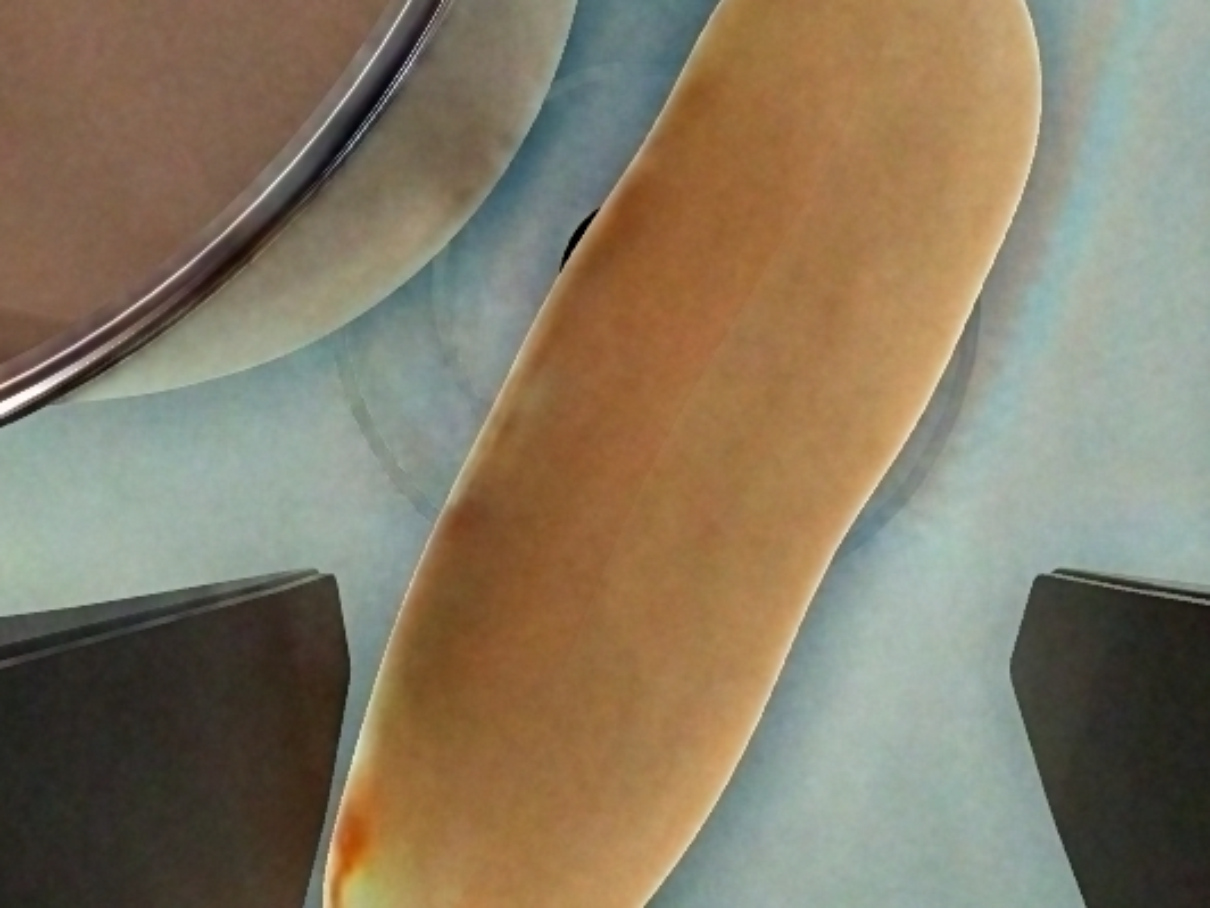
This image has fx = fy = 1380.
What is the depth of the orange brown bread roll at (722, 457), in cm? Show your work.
Actual size ~ 3.1 cm
Edge pixels: (518, 350), (850, 525)
Size in the image = sqrt((850 - 518)**2 + (525 - 350)**2) = 375 px
Distance from the camera = focal length * actual size / size in the image = 1380 * 3.1 / 375 = 11.4 cm
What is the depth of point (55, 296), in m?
0.13
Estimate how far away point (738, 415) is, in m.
0.10
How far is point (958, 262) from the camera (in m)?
0.11
